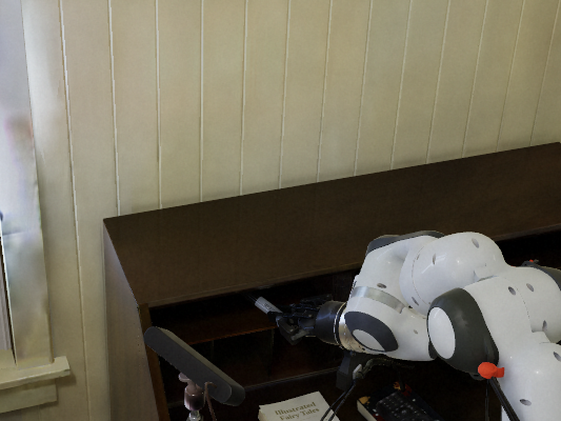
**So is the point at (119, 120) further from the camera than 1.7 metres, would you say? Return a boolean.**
True

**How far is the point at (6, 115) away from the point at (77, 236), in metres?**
0.33 metres

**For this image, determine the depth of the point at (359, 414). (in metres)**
2.23 metres

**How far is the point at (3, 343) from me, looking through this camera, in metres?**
2.46 metres

